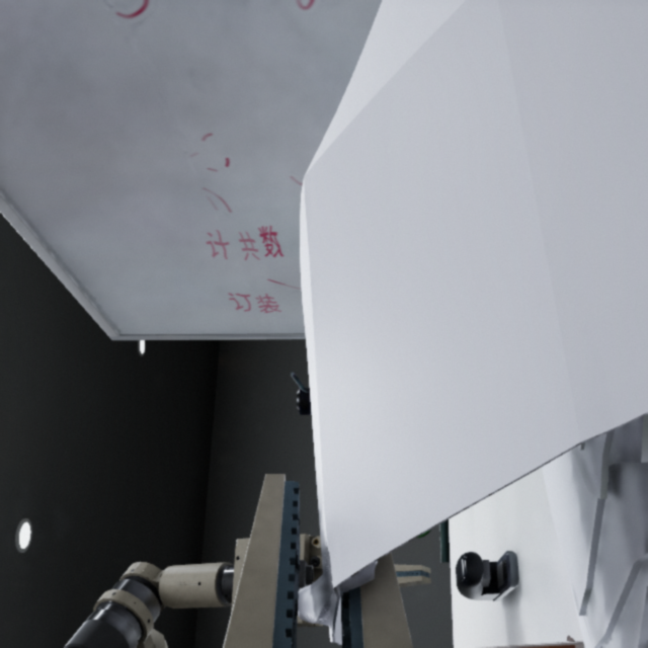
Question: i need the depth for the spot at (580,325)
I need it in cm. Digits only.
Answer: 9.1

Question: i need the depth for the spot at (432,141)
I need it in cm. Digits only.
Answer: 12.4

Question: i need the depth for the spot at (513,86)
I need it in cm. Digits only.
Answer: 10.9

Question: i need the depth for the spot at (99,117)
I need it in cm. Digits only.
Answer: 64.2

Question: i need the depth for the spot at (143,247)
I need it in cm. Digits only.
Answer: 85.0

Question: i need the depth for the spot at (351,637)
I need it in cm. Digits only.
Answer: 12.4

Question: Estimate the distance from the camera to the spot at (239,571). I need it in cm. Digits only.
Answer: 75.1

